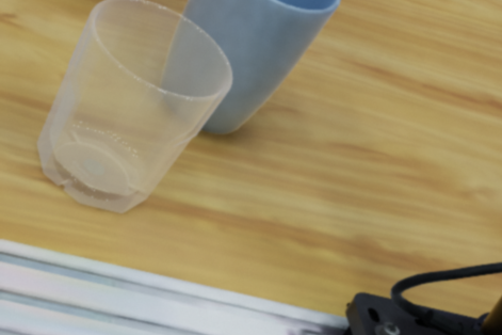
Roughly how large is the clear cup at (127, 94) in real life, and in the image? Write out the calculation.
Real size ≈ 11.3 cm
Edges: (62, 184), (184, 17)
Size in the image = √((184 − 62)² + (184 − 17)²) = 207 px
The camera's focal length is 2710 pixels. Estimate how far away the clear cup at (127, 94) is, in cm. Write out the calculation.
Distance from the camera = focal length × real size ÷ size in the image = 2710 × 11.3 ÷ 207 = 147.9 cm
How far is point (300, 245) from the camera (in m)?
1.53
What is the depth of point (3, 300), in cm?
135.4
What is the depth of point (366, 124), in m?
1.67
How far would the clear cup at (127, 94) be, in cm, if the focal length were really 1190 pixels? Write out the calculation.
Distance from the camera = focal length × real size ÷ size in the image = 1190 × 11.3 ÷ 207 = 65.0 cm
